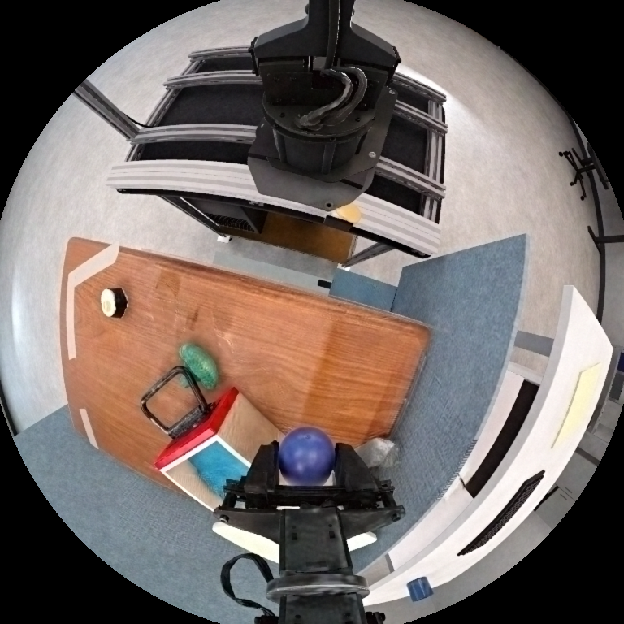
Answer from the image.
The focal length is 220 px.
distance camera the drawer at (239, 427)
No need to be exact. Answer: 7 inches.
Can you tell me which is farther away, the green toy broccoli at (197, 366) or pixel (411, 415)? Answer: Pixel (411, 415).
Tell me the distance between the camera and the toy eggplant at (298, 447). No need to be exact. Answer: 5 inches.
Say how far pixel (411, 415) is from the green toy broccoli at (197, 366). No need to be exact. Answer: 10 inches.
